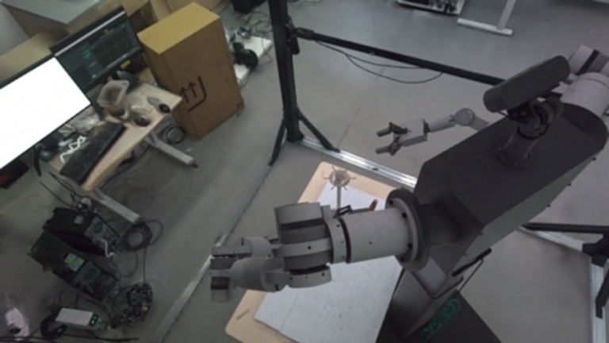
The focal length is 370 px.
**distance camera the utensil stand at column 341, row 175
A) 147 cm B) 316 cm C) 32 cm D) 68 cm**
A

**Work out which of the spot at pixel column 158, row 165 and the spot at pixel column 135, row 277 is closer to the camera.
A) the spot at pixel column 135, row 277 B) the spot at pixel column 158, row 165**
A

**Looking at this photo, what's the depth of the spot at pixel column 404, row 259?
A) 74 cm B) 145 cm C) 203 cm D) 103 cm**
A

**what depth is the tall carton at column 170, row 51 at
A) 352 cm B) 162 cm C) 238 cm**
C

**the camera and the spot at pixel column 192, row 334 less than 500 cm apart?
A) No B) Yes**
B

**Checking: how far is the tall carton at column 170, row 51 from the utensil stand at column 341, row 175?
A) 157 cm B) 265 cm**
A

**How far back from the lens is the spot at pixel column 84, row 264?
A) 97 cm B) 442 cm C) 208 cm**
C

